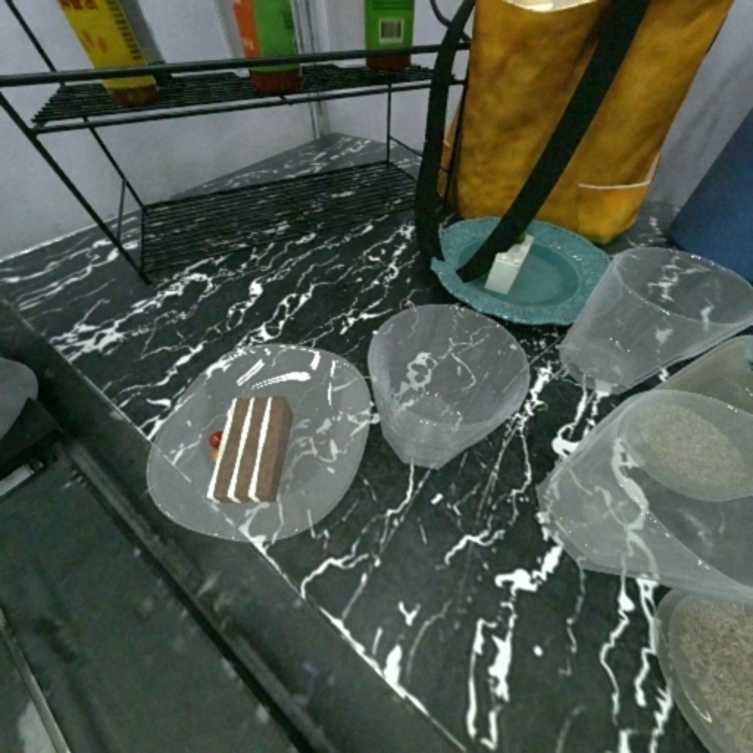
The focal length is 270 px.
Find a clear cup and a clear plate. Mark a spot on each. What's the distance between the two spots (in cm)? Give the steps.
Clear cup: at (647, 453), depth ≈ 16.2 cm
Clear plate: at (180, 474), depth ≈ 18.7 cm
Gap across the image ≈ 29.5 cm
Depth gap = 18.7 − 16.2 = 2.5 cm
Straight-line distance = √(gap across the image² + depth gap²) = √(29.5² + 2.5²) = 29.6 cm
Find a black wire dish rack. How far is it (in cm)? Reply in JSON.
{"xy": [202, 84], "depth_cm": 30.8}
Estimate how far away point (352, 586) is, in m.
0.162
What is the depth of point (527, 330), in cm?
28.1
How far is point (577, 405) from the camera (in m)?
0.230
